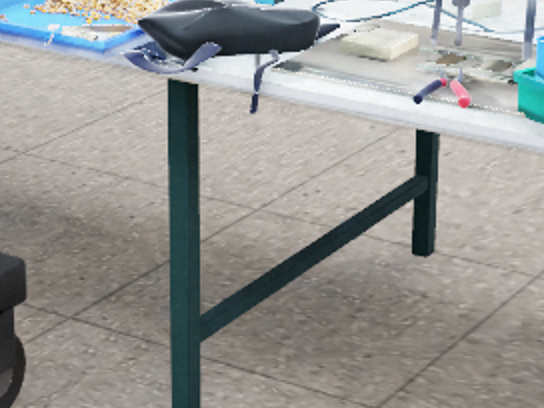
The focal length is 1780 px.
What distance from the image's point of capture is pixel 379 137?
4659mm

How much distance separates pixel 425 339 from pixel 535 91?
110.0 centimetres

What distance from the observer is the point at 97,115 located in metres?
4.809

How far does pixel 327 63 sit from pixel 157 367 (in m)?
0.879

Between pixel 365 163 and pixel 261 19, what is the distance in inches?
66.40

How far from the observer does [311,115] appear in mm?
4822

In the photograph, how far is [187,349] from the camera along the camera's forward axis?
3.102 metres

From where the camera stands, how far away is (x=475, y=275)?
3830mm

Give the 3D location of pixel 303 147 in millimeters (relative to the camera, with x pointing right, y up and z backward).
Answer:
(80, 146, -4582)

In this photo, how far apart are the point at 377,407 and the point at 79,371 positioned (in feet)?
1.885

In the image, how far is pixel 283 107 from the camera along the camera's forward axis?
4885mm

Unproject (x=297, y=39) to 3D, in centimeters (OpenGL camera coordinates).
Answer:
(4.0, 26.3, -284.4)

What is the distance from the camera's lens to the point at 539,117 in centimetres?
253.0

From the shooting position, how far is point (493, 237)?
4.030 m

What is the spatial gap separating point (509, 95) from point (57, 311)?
1.333 metres

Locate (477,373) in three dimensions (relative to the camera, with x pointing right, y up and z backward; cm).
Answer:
(38.9, -32.1, -339.9)

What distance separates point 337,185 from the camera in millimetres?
4328
